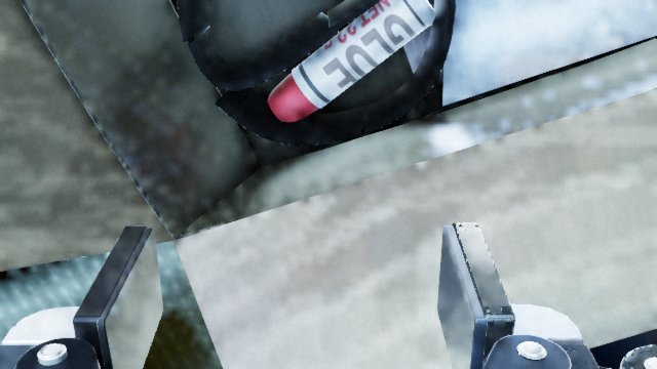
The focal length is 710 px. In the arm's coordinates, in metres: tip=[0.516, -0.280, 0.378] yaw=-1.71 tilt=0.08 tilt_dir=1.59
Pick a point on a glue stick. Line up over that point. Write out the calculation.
Glue stick: pixel (363, 38)
Spot straight below the gripper: (359, 12)
Gap right in the image: about 0.002 m
Gap up in the image: about -0.016 m
Image right, in the arm's axes = (cos(yaw), sin(yaw)) = (cos(-1.71), sin(-1.71)) = (-0.139, -0.990)
Image up, in the arm's axes = (-sin(yaw), cos(yaw)) = (0.990, -0.139)
Move = gap right * image right + gap up * image up = 0.002 * (-0.139, -0.990) + (-0.016) * (0.990, -0.139) = (-0.016, 0.000) m
New position = tip + move = (0.516, -0.280) + (-0.016, 0.000) = (0.500, -0.280) m
Length of the move = sqrt((-0.016)^2 + 0.000^2) = 0.016 m
Already lined up (within 0.02 m)? 0.016 < 0.02, so yes
